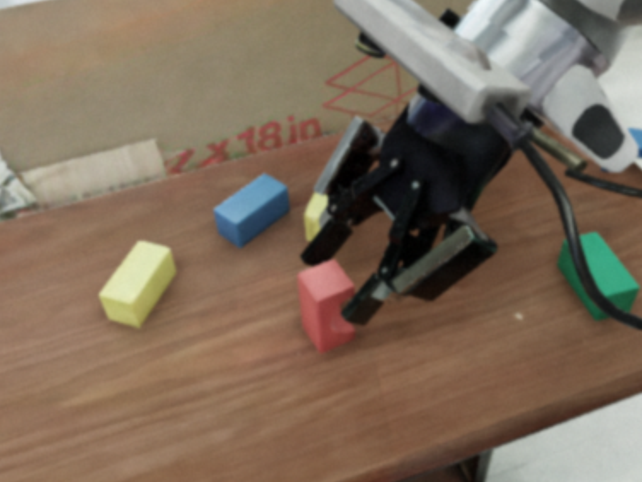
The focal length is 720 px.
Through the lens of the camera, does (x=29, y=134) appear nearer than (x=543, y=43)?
No

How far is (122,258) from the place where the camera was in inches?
23.53

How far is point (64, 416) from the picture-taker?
1.625 feet

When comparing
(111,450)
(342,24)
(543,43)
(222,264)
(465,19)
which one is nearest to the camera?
(543,43)

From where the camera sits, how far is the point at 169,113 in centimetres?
66.3

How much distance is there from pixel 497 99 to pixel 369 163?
0.603 feet

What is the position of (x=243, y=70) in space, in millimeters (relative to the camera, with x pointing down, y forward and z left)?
(-157, 666, 72)

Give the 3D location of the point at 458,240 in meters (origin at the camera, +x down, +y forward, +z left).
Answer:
(0.000, 0.418, -0.079)

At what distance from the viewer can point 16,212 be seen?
0.656m

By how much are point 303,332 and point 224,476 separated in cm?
12.2

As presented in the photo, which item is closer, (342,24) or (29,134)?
(29,134)

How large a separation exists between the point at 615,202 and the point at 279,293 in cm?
29.8

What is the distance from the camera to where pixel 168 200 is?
64.5 centimetres

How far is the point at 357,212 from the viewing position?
498 millimetres

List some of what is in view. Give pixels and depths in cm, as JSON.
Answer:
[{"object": "long yellow block", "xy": [140, 281], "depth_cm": 53.9}, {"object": "blue rectangular block", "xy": [231, 221], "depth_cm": 58.1}]

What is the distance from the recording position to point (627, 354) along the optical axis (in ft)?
1.673

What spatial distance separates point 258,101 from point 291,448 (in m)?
0.345

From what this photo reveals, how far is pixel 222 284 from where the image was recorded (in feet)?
1.879
